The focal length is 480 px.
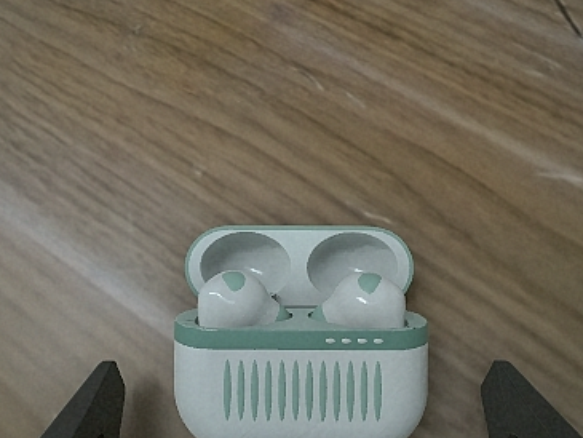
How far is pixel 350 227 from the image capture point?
0.416 ft

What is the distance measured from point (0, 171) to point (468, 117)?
152 millimetres

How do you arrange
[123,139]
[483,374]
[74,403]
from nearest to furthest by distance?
[74,403] < [483,374] < [123,139]

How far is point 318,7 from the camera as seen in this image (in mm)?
173

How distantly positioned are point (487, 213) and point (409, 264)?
0.124 feet

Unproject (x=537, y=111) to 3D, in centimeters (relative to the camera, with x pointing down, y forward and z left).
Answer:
(-3.6, 16.0, -8.2)

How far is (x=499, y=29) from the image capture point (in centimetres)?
17.1

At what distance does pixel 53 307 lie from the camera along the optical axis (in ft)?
0.444

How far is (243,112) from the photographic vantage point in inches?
6.20

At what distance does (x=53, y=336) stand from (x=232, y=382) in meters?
0.059

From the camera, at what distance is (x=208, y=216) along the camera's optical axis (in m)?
0.145

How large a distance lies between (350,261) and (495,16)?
4.28 inches

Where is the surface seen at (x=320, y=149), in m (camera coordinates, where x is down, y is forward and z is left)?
(-0.023, 0.154, -0.009)

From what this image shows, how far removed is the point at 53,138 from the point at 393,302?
0.118m

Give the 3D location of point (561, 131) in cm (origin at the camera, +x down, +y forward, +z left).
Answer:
(-2.9, 15.8, -8.8)

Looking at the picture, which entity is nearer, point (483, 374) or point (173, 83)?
point (483, 374)

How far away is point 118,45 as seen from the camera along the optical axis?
0.542ft

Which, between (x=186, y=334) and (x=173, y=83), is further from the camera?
(x=173, y=83)

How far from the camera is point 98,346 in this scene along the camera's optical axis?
0.132 m

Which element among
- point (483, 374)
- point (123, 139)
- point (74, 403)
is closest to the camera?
point (74, 403)

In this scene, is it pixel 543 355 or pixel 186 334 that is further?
pixel 543 355

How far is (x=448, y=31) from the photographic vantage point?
0.171 meters

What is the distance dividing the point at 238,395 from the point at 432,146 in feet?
0.319
